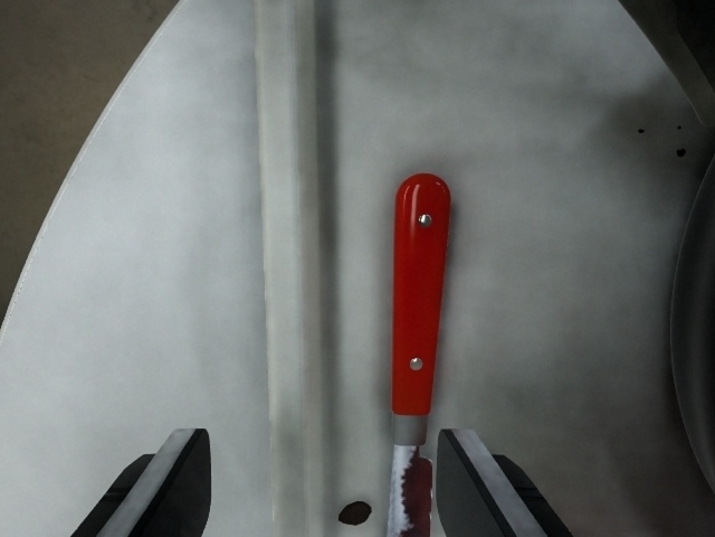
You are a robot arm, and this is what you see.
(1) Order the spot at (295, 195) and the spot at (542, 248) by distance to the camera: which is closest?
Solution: the spot at (295, 195)
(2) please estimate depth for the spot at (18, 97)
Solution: 81.4 centimeters
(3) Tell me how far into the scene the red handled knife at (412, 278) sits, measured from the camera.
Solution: 14.2 centimeters
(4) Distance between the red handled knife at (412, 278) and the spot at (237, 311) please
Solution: 6.8 centimeters
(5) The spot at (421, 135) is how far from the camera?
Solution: 14.4 centimeters
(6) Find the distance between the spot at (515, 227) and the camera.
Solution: 15.1 centimeters
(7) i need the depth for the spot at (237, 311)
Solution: 15.5 centimeters
